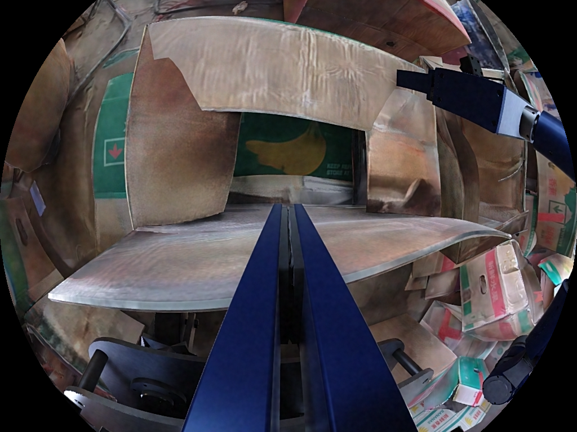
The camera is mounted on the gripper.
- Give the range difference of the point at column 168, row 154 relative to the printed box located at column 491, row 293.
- roughly -0.181 m
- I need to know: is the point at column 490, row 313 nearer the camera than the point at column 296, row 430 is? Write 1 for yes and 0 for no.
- 0
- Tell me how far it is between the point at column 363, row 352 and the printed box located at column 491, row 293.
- roughly 0.746 m
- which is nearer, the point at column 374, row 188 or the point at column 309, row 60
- the point at column 309, row 60
